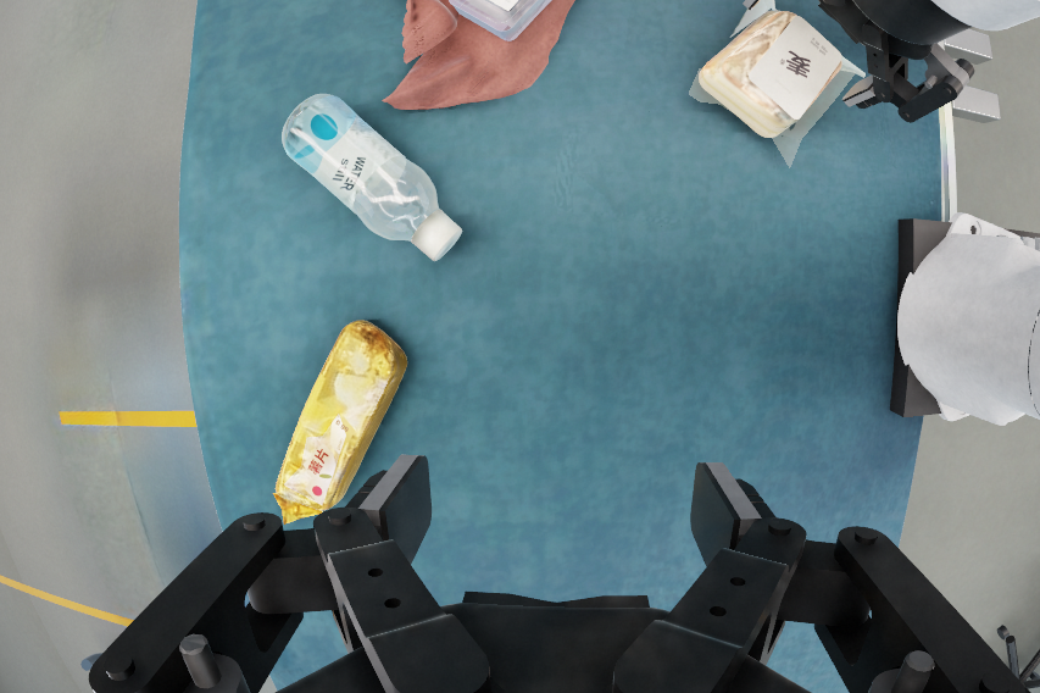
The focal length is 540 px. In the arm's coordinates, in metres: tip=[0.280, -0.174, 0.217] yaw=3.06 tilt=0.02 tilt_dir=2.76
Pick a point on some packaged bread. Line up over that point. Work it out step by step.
Packaged bread: pixel (789, 59)
Where the gripper would land: (560, 337)
Offset right in the image ≈ 0.151 m
Offset up in the image ≈ 0.212 m
Image right, in the arm's axes = (cos(yaw), sin(yaw)) = (cos(3.06), sin(3.06)) = (-0.997, 0.082)
Image up, in the arm's axes = (-sin(yaw), cos(yaw)) = (-0.082, -0.997)
Move = offset right × image right + offset up × image up = 0.151 × (-0.997, 0.082) + 0.212 × (-0.082, -0.997) = (-0.168, -0.199) m
Goal = tip + move = (0.280, -0.174) + (-0.168, -0.199) = (0.112, -0.373) m
Length of the move = √((-0.168)² + (-0.199)²) = 0.260 m
Lined up before the move (within 0.02 m)? 0.260 ≥ 0.02, so no
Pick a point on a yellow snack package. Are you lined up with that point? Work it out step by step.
Yellow snack package: pixel (366, 389)
Where the gripper would land: (560, 337)
Offset right in the image ≈ -0.145 m
Offset up in the image ≈ -0.036 m
Image right, in the arm's axes = (cos(yaw), sin(yaw)) = (cos(3.06), sin(3.06)) = (-0.997, 0.082)
Image up, in the arm's axes = (-sin(yaw), cos(yaw)) = (-0.082, -0.997)
Move = offset right × image right + offset up × image up = -0.145 × (-0.997, 0.082) + (-0.036) × (-0.082, -0.997) = (0.148, 0.024) m
Goal = tip + move = (0.280, -0.174) + (0.148, 0.024) = (0.428, -0.150) m
Length of the move = √(0.148² + 0.024²) = 0.150 m
Lined up (within 0.02 m)? 0.150 ≥ 0.02, so no
